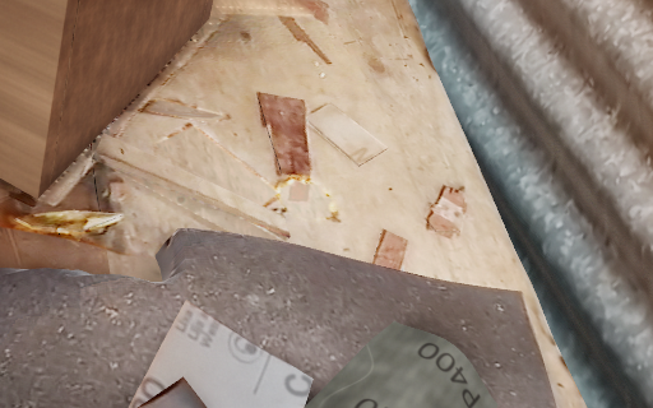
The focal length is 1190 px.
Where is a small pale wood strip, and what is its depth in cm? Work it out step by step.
Position in the image: (359, 142)
Endpoints: (316, 112), (374, 158)
Apparent size = √((374 - 316)² + (158 - 112)²) = 74 px
Physical size ≈ 4.5 cm
Depth = focal length · physical size / apparent size = 1190 · 4.5 / 74 = 72.4 cm
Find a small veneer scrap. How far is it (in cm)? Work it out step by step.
Position in the image: (452, 214)
Endpoints: (432, 203), (462, 218)
Apparent size = √((462 - 432)² + (218 - 203)²) = 34 px
Physical size ≈ 1.9 cm
Depth = focal length · physical size / apparent size = 1190 · 1.9 / 34 = 66.5 cm
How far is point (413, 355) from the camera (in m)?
0.563
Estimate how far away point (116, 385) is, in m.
0.513
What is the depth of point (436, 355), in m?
0.564
